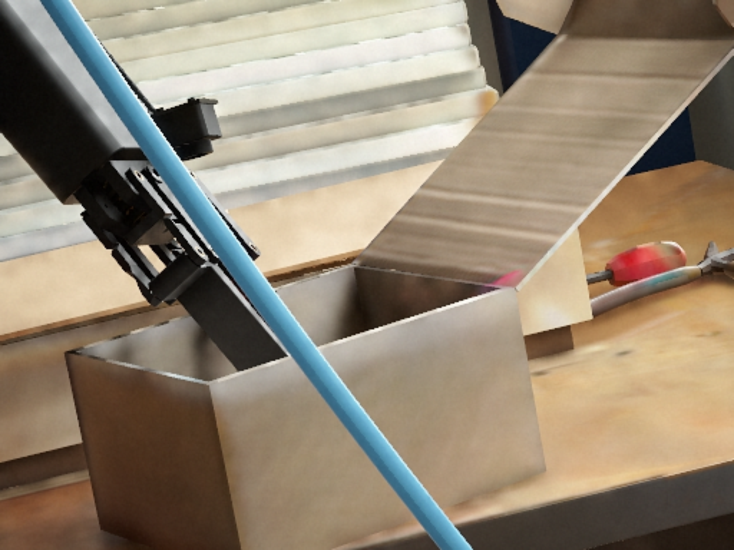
What's the as-the-crow-flies distance from point (422, 547) to the pliers at (657, 282)?
=> ~0.41 metres
Between point (654, 407) and the pliers at (657, 282), which is further from where the shot was taken?
=> the pliers at (657, 282)
how far between point (558, 282) and point (654, 407)
=> ~0.14 metres
nearer the camera? point (389, 50) or point (241, 394)
=> point (241, 394)
When you look at this picture and think about how far things are from the camera, which would you say is nearer, point (558, 282) or point (422, 547)?
=> point (422, 547)
